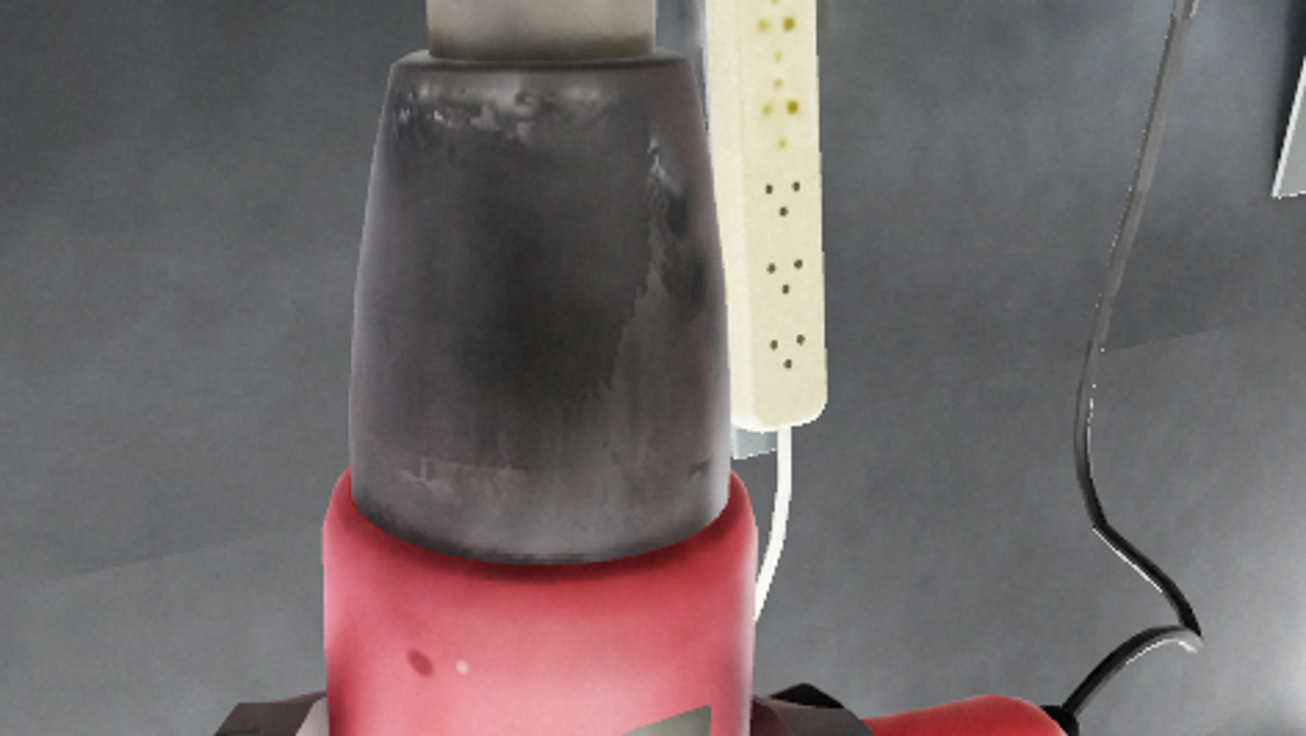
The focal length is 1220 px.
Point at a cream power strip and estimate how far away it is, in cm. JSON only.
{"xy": [781, 255], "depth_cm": 63.7}
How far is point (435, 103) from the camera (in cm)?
16.0
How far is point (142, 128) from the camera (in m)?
0.559
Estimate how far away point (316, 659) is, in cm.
64.8
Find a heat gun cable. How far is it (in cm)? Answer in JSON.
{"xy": [1160, 109], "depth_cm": 30.3}
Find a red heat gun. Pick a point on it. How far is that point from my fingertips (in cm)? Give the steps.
Where the fingertips would meet: pixel (535, 694), depth: about 23.3 cm
Red heat gun: pixel (488, 314), depth: about 16.2 cm
Forward = object depth - fingertip depth = 16.2 - 23.3 = -7.1 cm
Right of the fingertips: about -1.0 cm
Down from the fingertips: about -6.3 cm
Total distance = sqrt(forward^2 + right^2 + down^2) = sqrt((-7.1)^2 + (-1.0)^2 + (-6.3)^2) = 9.5 cm
